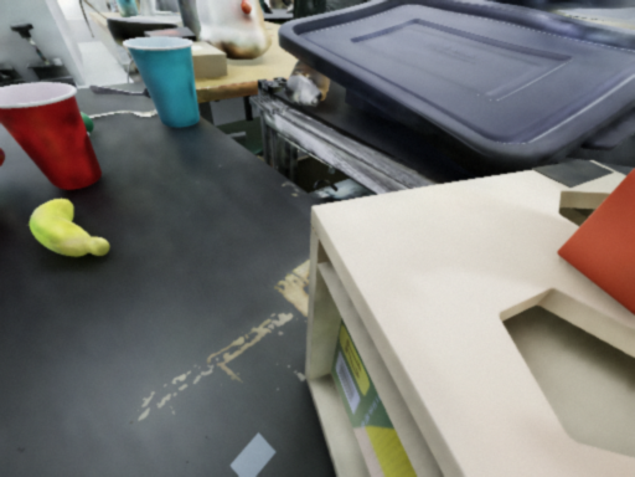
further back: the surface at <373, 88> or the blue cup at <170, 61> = blue cup at <170, 61>
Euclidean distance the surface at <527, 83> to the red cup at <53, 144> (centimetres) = 48
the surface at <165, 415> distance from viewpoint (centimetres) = 16
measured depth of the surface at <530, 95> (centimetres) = 24
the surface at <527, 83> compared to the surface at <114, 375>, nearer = surface at <114, 375>
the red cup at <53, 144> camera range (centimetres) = 29
